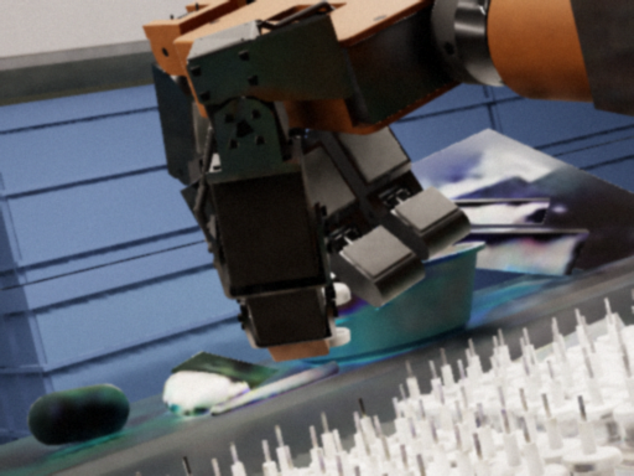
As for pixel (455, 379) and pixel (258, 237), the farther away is pixel (455, 379).
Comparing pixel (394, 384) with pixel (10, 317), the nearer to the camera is pixel (394, 384).
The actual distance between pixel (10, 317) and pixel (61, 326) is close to 0.4 ft.
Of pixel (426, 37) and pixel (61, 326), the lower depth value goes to pixel (426, 37).
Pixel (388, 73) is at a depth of 1.3 ft.
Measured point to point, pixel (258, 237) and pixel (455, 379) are 2.7 ft apart.
